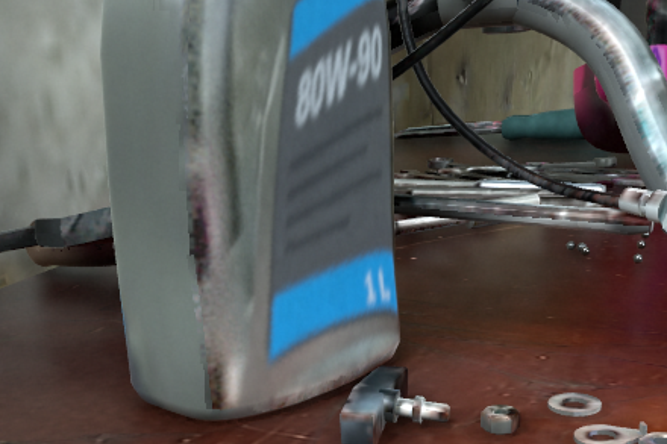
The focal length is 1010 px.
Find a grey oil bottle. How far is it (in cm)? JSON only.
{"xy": [273, 197], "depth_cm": 33.0}
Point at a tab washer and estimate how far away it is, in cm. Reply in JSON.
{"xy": [582, 438], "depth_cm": 31.0}
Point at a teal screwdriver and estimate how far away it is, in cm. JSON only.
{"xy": [525, 126], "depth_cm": 97.6}
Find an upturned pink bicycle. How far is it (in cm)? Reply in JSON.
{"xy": [652, 100], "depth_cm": 37.4}
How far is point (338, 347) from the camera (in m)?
0.36
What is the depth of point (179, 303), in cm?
32.8
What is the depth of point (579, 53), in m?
0.40
